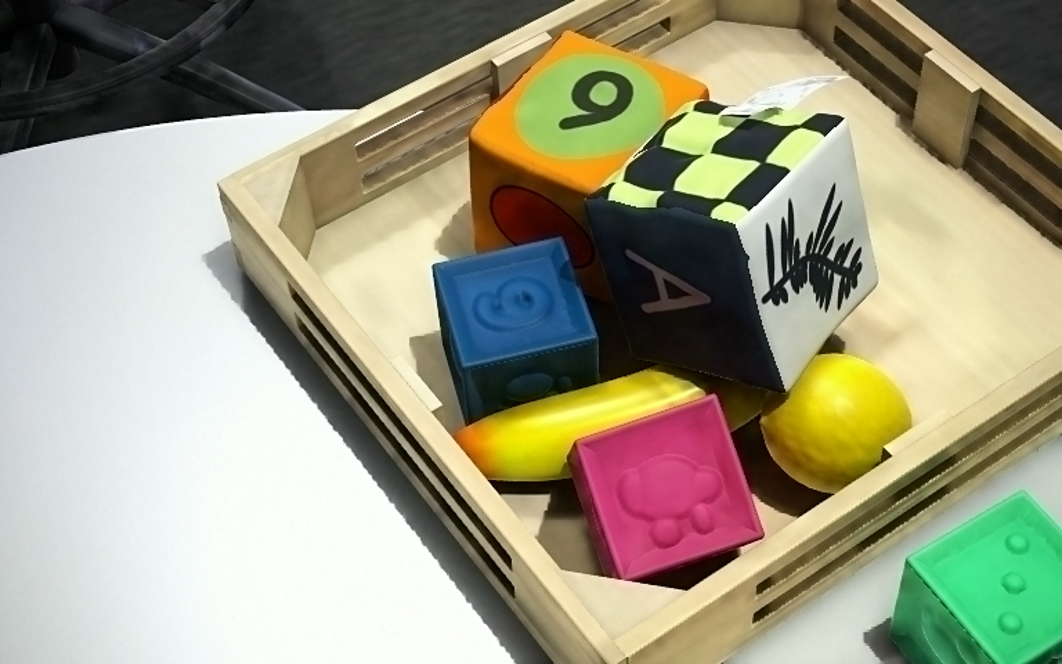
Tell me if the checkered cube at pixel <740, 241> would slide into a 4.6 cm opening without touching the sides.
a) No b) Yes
a
